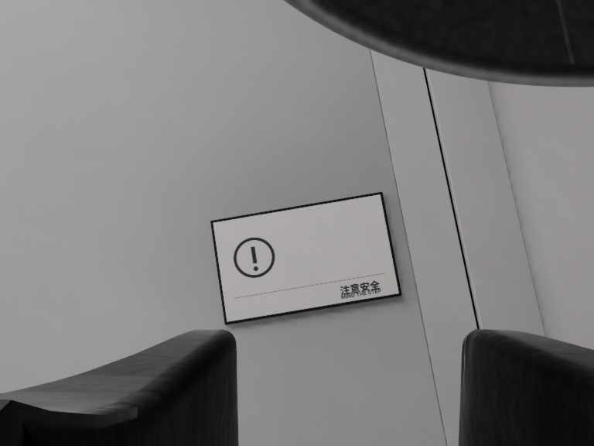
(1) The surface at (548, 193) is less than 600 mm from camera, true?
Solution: No
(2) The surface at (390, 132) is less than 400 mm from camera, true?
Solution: No
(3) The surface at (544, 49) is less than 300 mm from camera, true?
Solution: Yes
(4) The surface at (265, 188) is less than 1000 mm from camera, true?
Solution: Yes
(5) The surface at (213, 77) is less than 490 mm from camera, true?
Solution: No
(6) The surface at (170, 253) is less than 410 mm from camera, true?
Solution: No
